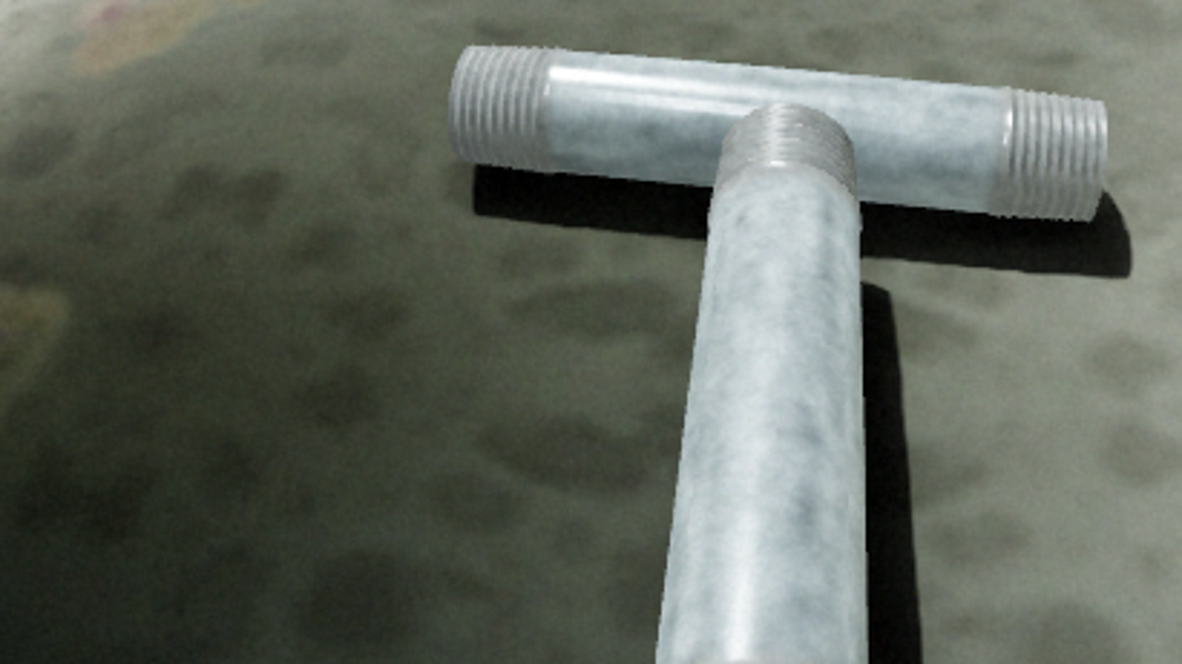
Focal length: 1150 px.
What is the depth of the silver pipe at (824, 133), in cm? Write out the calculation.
Actual size ≈ 9.9 cm
Opposite edges: (448, 97), (1106, 161)
Size in the image = √((1106 - 448)² + (161 - 97)²) = 661 px
Distance = focal length × actual size / size in the image = 1150 × 9.9 / 661 = 17.2 cm
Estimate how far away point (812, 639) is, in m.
0.09
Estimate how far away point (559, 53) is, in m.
0.18
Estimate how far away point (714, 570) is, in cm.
9.7
